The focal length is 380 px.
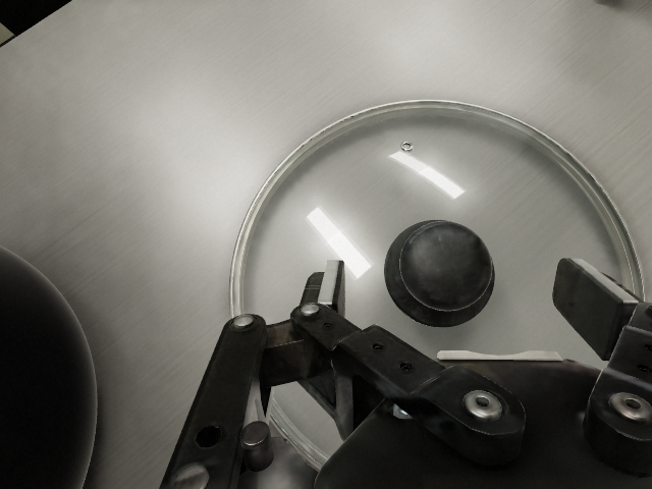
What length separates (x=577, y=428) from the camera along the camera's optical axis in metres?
0.070

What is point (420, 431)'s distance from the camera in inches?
2.84

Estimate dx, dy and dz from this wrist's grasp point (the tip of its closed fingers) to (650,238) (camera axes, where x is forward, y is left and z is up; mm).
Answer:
(64, -154, 13)

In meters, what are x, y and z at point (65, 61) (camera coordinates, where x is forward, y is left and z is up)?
(0.313, 0.203, 0.143)

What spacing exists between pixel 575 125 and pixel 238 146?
235mm

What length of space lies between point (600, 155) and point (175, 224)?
0.956 feet

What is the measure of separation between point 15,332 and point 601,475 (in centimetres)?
22.4

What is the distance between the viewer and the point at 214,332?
0.246 m

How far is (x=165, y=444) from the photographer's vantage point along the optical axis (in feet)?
0.762

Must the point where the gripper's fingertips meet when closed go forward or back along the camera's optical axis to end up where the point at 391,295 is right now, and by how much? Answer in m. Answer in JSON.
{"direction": "forward", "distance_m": 0.041}

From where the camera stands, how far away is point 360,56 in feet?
0.936

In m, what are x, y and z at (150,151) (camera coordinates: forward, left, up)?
(0.284, 0.126, 0.067)

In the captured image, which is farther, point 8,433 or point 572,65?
point 572,65

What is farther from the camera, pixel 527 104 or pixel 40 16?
pixel 40 16

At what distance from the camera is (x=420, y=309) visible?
198mm

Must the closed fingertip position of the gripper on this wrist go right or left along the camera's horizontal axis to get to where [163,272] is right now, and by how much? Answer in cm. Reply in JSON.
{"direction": "left", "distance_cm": 15.8}

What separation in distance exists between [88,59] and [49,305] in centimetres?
20.5

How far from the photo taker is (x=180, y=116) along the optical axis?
0.947ft

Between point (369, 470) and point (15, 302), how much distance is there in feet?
0.670

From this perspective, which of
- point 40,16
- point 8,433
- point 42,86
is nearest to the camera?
point 8,433

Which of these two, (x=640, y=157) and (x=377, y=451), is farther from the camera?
(x=640, y=157)

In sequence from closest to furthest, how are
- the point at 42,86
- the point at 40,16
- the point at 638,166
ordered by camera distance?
the point at 638,166 → the point at 42,86 → the point at 40,16

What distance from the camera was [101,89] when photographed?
0.992ft

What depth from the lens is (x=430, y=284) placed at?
179mm

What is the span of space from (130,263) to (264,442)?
0.744 ft

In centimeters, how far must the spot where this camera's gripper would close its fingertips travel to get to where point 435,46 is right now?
19.8

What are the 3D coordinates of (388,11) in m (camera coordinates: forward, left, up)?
(0.293, -0.049, 0.180)
